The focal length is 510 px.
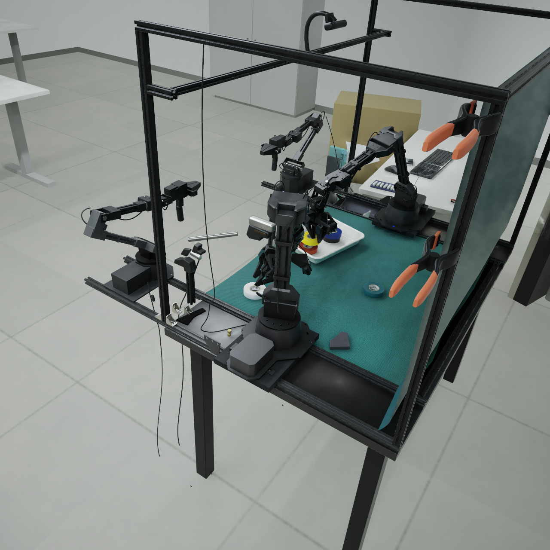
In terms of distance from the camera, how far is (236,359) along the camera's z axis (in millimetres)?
1344

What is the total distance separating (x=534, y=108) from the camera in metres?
1.350

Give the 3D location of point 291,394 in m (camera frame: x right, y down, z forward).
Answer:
(0.043, 0.317, 1.356)

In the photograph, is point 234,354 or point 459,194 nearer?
point 459,194

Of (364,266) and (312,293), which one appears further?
(364,266)

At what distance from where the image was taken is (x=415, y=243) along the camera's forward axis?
2.058m

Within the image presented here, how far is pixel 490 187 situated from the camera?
1172 millimetres

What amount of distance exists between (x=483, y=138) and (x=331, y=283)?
3.397ft

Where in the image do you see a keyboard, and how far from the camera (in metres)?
(432, 167), 2.746 metres

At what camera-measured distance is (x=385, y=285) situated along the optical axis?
5.917ft

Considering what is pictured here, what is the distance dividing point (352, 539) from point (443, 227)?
1.285m

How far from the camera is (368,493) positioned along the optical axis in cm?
142.5

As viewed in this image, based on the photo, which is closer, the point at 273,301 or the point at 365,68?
the point at 365,68

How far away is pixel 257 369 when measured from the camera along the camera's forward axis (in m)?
1.351

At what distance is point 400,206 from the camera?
207.6cm

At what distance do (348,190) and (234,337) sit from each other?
111.4 centimetres

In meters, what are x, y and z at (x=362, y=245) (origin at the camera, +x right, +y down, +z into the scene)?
(0.348, -0.115, 2.019)

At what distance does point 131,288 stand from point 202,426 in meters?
0.550
